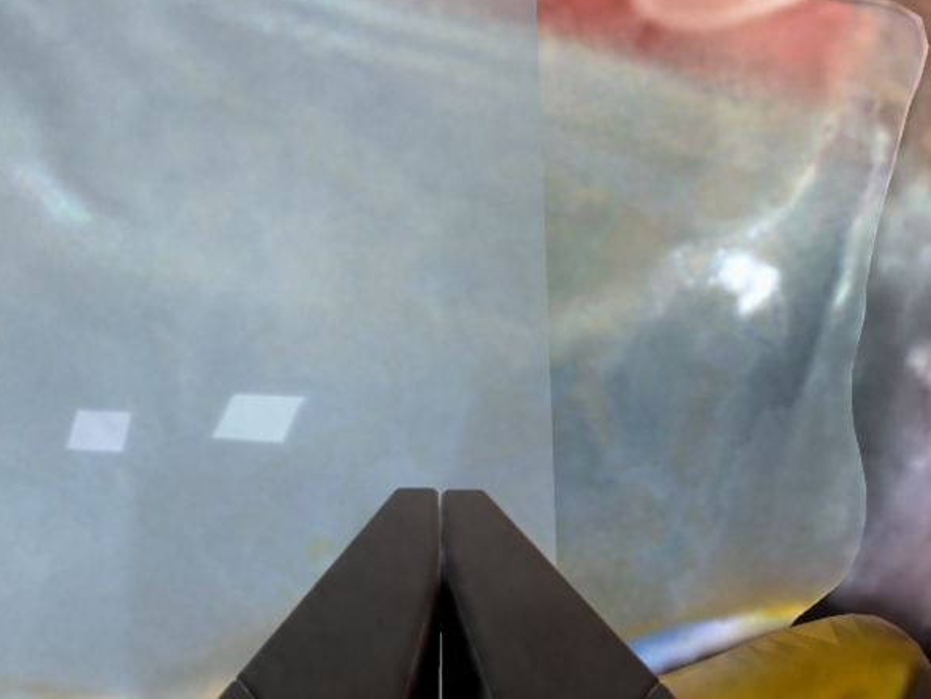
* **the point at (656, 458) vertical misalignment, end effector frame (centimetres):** down by 3.6
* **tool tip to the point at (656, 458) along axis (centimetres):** 7.5
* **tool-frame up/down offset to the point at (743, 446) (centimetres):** down by 3.3
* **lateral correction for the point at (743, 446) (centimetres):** right by 5.6
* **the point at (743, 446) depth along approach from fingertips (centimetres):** 7.6
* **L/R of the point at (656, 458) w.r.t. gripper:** right
